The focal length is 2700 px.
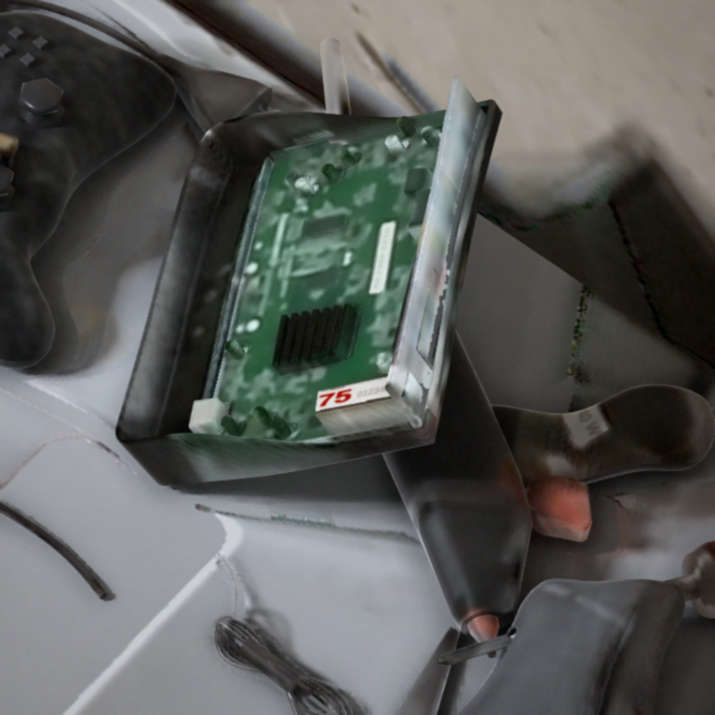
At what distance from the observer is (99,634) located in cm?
103.1

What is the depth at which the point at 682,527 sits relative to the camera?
3.549 feet

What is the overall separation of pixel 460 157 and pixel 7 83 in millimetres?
193

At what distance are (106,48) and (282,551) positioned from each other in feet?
0.780

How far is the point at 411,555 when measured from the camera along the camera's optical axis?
106.3 cm

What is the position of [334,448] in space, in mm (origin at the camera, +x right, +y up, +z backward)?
(-9, -34, -1014)

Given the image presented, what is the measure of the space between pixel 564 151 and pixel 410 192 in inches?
4.88

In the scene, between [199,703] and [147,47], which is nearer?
[199,703]

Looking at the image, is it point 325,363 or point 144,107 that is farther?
point 144,107

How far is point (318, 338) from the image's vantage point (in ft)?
3.443

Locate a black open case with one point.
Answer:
(194, 247)

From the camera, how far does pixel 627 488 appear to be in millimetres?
1090

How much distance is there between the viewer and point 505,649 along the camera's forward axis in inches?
40.05

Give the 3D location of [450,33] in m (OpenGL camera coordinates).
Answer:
(0.040, 0.141, -1.176)

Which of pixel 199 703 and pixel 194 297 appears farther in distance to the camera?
pixel 194 297

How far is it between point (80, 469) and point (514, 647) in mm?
191

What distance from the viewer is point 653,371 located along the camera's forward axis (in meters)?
1.122

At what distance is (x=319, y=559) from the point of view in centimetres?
105.8
